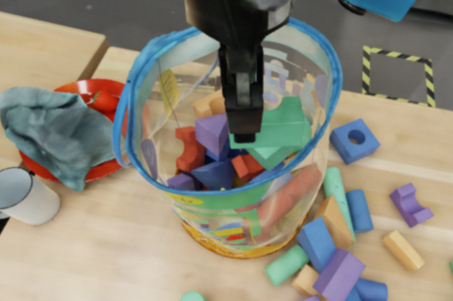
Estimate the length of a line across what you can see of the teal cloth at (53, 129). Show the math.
True size ≈ 15.1 cm
Endpoints: (30, 158), (80, 96)
Size in the image = √((80 − 30)² + (158 − 96)²) = 80 px
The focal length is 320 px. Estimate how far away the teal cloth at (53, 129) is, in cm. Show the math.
Depth = focal length × true size / size in the image = 320 × 15.1 / 80 = 60.4 cm
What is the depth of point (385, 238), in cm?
60.4
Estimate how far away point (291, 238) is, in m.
0.60
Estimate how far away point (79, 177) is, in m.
0.60
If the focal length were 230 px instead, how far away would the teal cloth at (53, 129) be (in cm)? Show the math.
Depth = focal length × true size / size in the image = 230 × 15.1 / 80 = 43.4 cm
